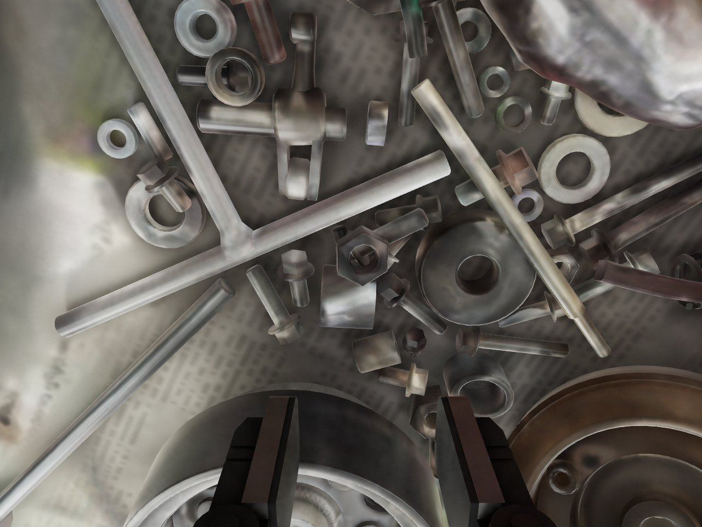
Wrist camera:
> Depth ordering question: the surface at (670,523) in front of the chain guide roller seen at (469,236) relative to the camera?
no
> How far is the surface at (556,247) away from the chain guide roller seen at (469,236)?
around 3.1cm
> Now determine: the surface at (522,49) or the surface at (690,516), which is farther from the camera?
the surface at (690,516)
